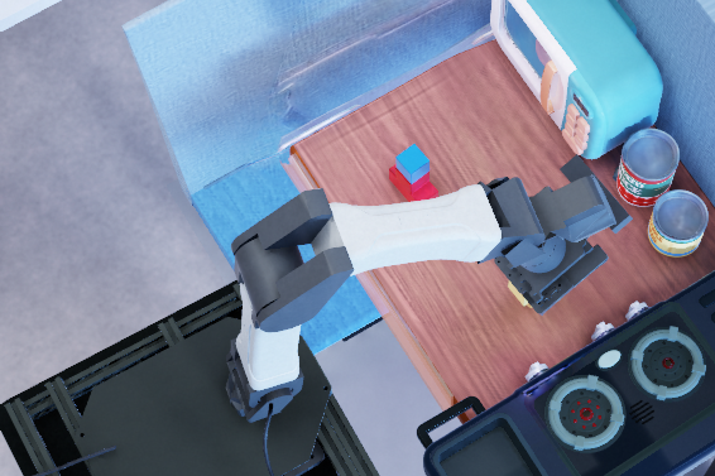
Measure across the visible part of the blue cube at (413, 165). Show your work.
Real size ≈ 3.9 cm
Edges: (403, 151), (422, 176)
Size in pixels = sqrt((422 - 403)^2 + (176 - 151)^2) = 31 px
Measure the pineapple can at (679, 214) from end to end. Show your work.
Real size ≈ 8.4 cm
Edges: (668, 257), (687, 190)
Size in pixels = sqrt((687 - 668)^2 + (257 - 190)^2) = 70 px
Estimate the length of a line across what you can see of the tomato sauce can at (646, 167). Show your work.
Real size ≈ 6.3 cm
Edges: (621, 159), (673, 176)
Size in pixels = sqrt((673 - 621)^2 + (176 - 159)^2) = 55 px
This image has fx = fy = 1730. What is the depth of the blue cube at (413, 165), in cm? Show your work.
Depth = focal length * real size / size in pixels = 1730 * 3.9 / 31 = 217.6 cm
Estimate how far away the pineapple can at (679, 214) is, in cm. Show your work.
Depth = focal length * real size / size in pixels = 1730 * 8.4 / 70 = 207.6 cm
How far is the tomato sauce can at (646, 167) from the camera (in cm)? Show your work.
Depth = focal length * real size / size in pixels = 1730 * 6.3 / 55 = 198.2 cm
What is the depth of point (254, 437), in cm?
198.0
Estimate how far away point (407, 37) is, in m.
2.347
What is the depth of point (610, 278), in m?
2.070
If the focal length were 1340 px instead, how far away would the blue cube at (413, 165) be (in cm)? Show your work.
Depth = focal length * real size / size in pixels = 1340 * 3.9 / 31 = 168.6 cm
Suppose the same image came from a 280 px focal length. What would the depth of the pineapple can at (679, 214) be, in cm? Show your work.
Depth = focal length * real size / size in pixels = 280 * 8.4 / 70 = 33.6 cm
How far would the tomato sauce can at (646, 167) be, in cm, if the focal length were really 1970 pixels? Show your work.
Depth = focal length * real size / size in pixels = 1970 * 6.3 / 55 = 225.7 cm
